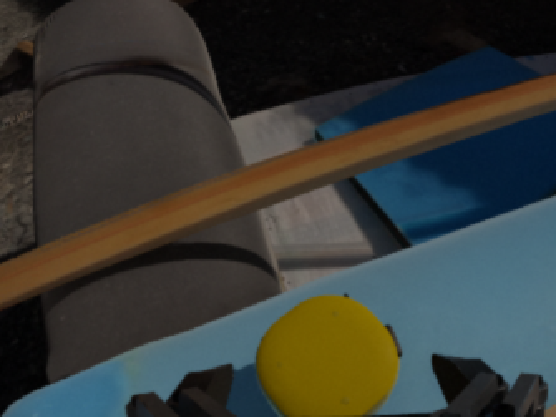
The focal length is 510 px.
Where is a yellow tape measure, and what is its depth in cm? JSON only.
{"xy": [349, 376], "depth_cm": 21.1}
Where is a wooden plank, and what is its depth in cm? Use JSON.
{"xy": [553, 95], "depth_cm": 49.6}
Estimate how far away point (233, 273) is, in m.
0.52
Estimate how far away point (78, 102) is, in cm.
60.1
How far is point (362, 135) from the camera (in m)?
0.47
